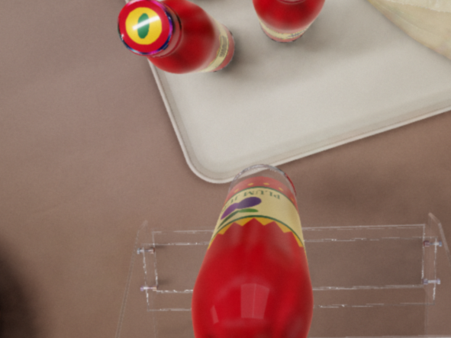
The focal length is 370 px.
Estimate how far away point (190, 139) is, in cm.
37.7
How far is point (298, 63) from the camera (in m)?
0.36
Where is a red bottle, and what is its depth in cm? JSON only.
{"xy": [259, 313], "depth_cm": 11.8}
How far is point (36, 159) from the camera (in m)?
0.39
